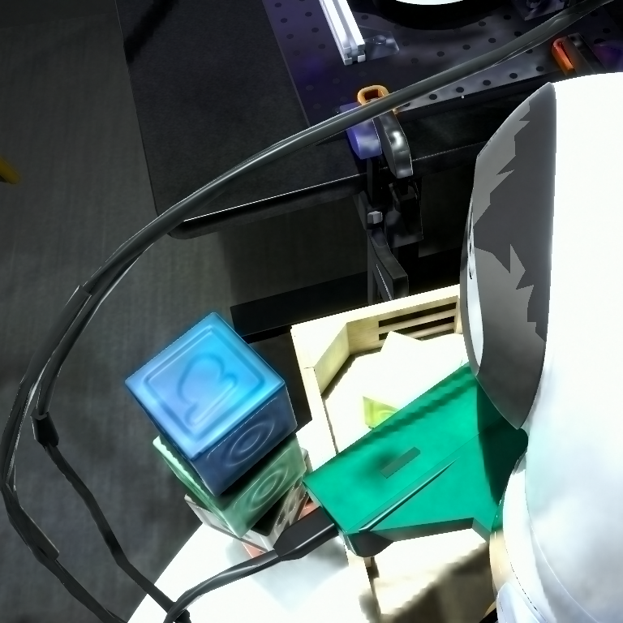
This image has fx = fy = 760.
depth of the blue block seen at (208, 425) ~32.8 cm.
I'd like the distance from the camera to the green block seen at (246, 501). ~38.1 cm.
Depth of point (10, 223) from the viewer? ~161.6 cm.
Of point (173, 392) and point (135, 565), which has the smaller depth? Point (173, 392).
